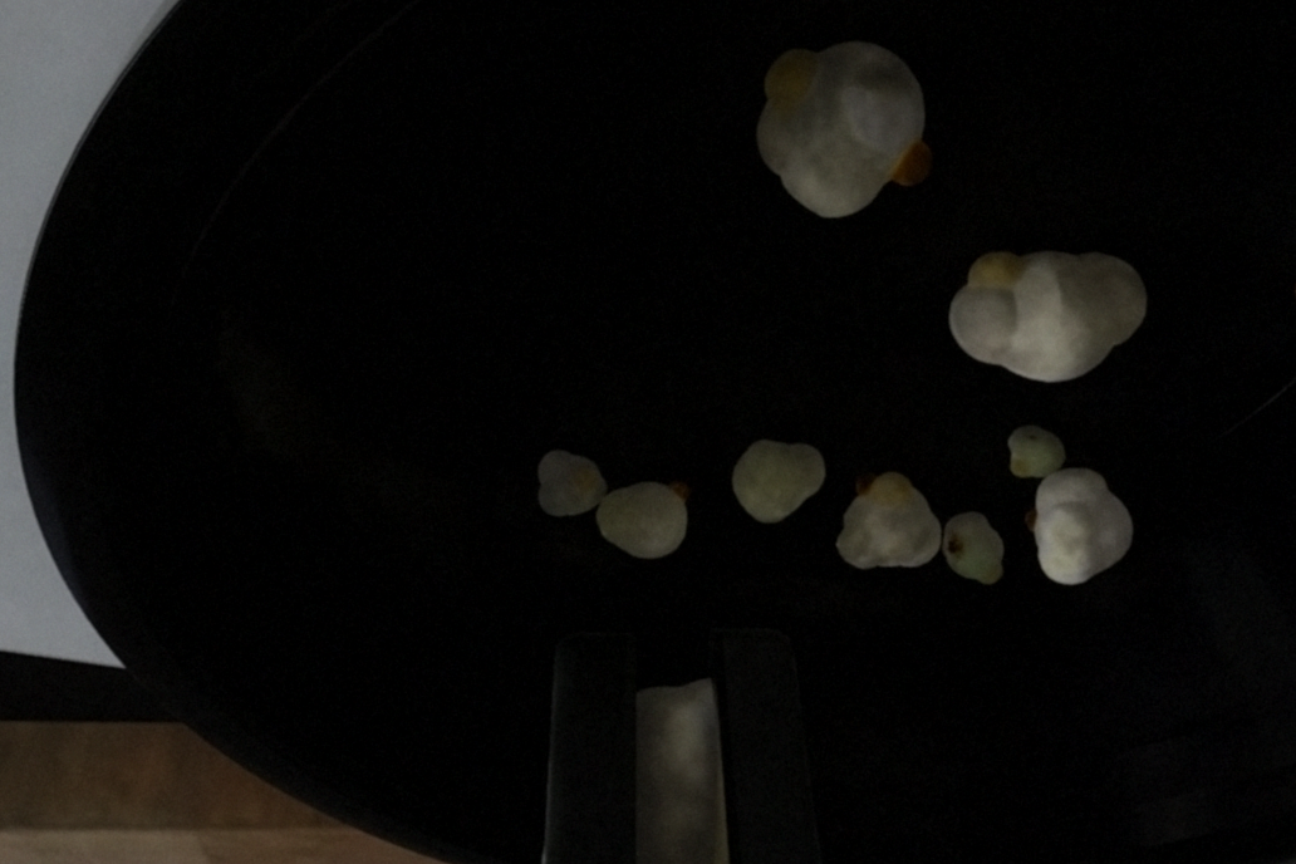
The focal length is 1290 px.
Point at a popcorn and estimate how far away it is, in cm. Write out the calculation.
Pixel: (986, 549)
Opposite edges: (972, 512), (972, 578)
Span in the image = 578 - 512 = 66 px
True span ≈ 1.0 cm
Depth = focal length * true span / span in the image = 1290 * 1.0 / 66 = 19.5 cm
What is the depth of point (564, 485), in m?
0.188
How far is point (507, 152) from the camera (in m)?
0.153
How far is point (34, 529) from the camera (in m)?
0.216
